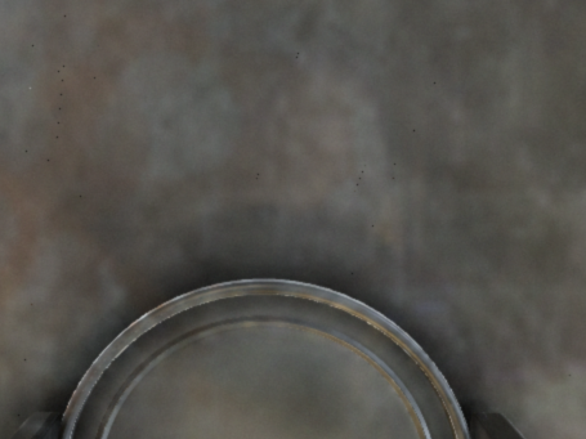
**Question:** Depth of the spot at pixel (514,318) from the viewer, in inches? Number only.
**Answer:** 6.6

**Question:** What is the Euclidean distance between the spot at pixel (112,162) and the spot at pixel (470,227), in inches? Number only.
**Answer:** 2.8

**Question:** distance from the spot at pixel (468,206) to the spot at pixel (102,416), in inches? Number only.
**Answer:** 3.2

